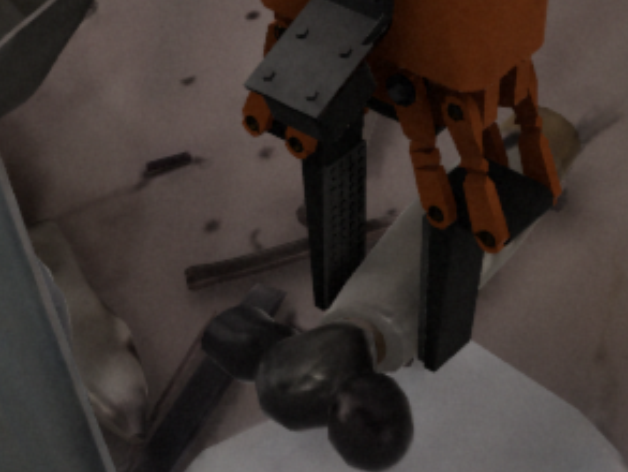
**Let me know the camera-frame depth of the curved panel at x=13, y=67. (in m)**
Around 0.606 m.

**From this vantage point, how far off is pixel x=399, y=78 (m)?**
Around 0.466 m.

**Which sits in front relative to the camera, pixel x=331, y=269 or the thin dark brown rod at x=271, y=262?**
Pixel x=331, y=269.

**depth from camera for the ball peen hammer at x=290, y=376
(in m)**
Around 0.521 m.

